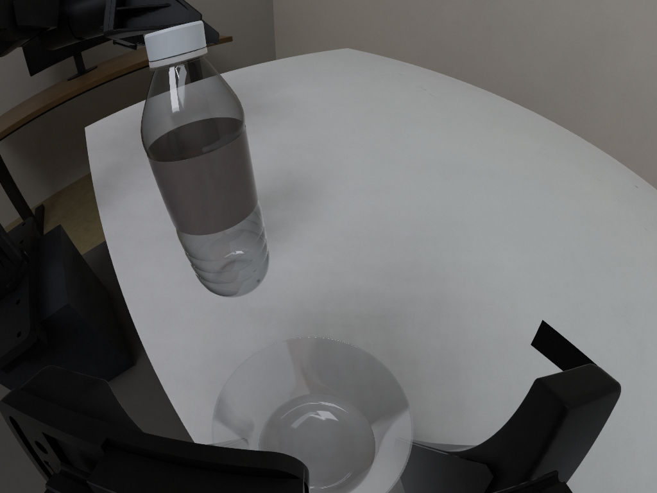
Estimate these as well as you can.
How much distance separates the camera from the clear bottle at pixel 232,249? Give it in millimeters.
approx. 175 millimeters
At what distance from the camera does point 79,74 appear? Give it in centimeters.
approx. 112.5 centimeters
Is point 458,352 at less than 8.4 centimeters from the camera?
no
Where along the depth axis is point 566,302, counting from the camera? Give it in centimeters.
approx. 21.0 centimeters
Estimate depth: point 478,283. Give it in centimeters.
approx. 22.6 centimeters
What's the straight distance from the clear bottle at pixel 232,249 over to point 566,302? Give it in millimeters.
approx. 269 millimeters
